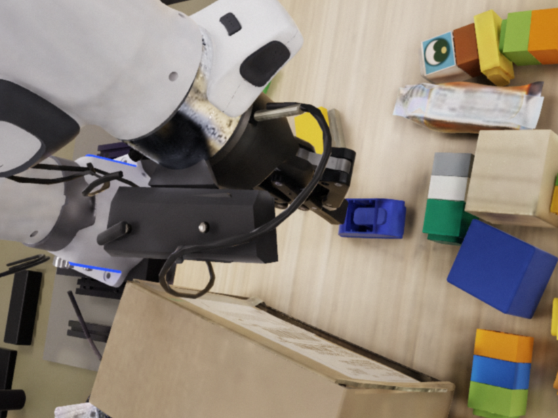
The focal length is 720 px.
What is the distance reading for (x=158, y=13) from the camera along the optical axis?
40.4cm

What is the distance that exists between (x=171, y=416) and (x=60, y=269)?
1.983ft

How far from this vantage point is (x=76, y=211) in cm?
87.8

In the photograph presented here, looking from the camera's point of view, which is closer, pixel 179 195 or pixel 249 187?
pixel 179 195

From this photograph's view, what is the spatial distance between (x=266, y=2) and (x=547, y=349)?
321 millimetres

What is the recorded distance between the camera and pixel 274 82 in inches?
29.44

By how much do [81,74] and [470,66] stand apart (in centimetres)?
33.2

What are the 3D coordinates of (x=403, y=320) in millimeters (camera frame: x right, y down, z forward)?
(105, 94, 607)

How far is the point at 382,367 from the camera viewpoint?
0.564m

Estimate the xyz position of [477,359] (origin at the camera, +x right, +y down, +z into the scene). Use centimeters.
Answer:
(14.6, 11.1, 52.8)

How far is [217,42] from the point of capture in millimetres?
441

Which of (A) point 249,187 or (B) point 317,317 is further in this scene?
(B) point 317,317

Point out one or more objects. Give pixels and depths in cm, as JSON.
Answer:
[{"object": "dark blue curved brick", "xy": [388, 214], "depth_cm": 61.0}, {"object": "wrapped snack bar", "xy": [446, 117], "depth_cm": 59.0}, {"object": "narrow yellow brick", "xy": [489, 54], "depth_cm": 56.5}, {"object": "blue toy block", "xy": [508, 288], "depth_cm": 50.3}, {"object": "wooden block", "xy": [526, 177], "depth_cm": 50.8}]

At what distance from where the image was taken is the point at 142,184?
96.7 cm

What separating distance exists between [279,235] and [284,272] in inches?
1.46

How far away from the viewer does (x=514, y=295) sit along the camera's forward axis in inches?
19.71

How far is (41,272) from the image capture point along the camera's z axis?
3.878 ft

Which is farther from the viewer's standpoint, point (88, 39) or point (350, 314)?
point (350, 314)
